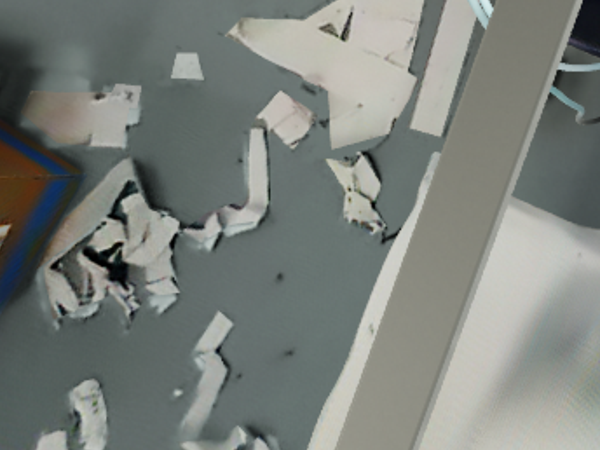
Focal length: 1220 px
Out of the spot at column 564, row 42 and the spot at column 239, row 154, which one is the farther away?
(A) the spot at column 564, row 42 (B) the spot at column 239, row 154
B
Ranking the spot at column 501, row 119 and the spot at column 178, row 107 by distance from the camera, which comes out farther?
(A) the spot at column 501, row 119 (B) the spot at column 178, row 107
B
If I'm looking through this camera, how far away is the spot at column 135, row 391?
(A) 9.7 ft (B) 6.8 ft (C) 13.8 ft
A
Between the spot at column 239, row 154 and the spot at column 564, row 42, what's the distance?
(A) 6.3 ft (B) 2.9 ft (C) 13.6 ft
A
